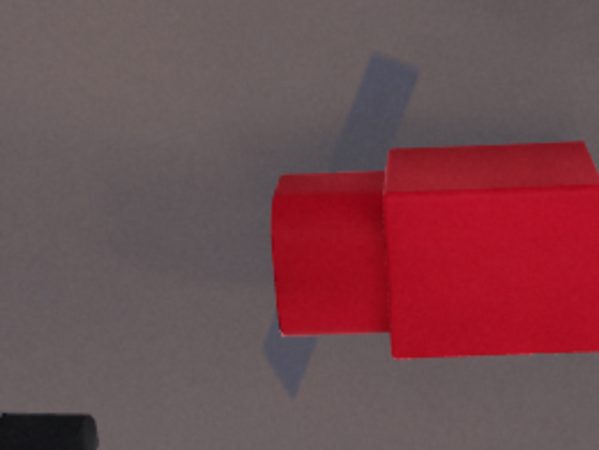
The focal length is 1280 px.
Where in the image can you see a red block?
(358, 257)

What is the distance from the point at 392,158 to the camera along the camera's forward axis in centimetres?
24.0

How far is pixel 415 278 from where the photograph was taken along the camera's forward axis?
0.732 feet

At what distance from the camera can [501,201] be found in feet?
0.71

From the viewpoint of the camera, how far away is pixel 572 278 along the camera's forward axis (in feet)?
0.72

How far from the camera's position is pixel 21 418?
0.15m

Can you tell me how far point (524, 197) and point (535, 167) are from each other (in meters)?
0.01

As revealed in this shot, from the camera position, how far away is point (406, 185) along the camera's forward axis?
0.731 ft

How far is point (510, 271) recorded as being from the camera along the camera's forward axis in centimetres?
22.1

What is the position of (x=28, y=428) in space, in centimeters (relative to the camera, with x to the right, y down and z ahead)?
(-3.0, 2.2, 14.5)

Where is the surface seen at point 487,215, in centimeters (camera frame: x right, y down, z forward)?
(3.2, -0.2, 21.8)

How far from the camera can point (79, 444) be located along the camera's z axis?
14.4cm
